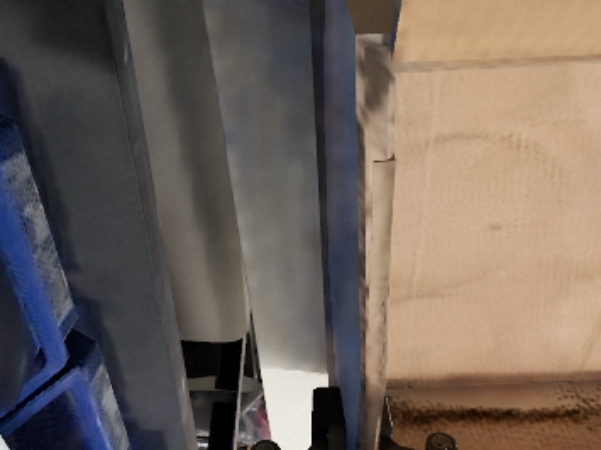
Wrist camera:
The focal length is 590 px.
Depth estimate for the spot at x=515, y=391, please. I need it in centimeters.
Its depth is about 32.5 cm.
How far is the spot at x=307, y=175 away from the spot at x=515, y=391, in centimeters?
18.1 cm or so.
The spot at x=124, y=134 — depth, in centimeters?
Looks like 26.3 cm.
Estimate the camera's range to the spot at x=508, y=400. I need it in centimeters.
It's 32.2 cm away.
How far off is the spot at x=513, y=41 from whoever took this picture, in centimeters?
It's 6.4 cm away.
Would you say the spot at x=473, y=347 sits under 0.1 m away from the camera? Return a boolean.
false
